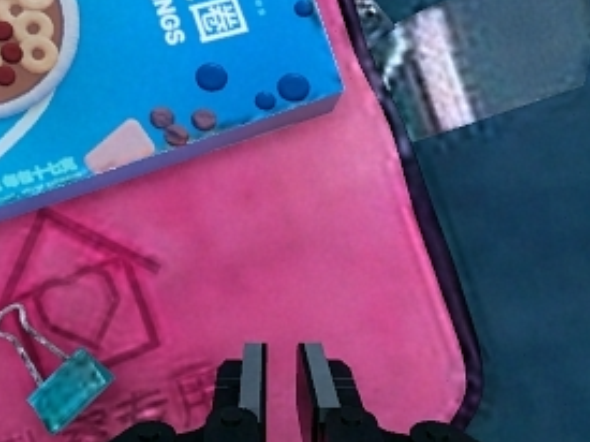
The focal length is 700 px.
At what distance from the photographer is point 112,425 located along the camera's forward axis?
0.29 m

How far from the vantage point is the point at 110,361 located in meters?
0.29

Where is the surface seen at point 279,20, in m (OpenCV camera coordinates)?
(-0.006, -0.073, 0.254)

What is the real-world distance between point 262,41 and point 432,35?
0.09 metres

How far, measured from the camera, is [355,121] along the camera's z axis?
0.974ft

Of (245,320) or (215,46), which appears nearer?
(215,46)

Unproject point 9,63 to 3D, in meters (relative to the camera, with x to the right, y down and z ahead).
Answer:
(-0.105, -0.058, 0.249)

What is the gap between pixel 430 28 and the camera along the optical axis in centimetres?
30.4

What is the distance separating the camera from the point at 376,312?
0.969ft

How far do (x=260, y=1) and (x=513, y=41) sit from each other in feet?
0.39

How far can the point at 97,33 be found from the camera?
0.823ft

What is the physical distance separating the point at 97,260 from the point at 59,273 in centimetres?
1.7

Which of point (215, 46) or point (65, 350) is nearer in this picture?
point (215, 46)

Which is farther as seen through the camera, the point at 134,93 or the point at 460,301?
the point at 460,301

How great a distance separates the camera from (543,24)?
30.6cm

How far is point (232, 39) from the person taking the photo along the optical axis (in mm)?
253
